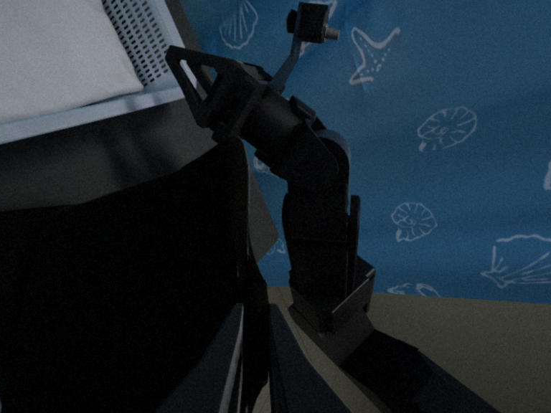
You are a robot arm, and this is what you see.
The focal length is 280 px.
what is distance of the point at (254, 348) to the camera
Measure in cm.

about 9.3 cm

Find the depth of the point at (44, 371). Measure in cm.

about 20.2 cm

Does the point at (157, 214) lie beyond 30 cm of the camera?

no

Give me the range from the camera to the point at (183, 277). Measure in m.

about 0.140 m

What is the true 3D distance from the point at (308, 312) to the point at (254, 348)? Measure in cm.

about 33.4 cm

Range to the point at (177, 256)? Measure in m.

about 0.149 m

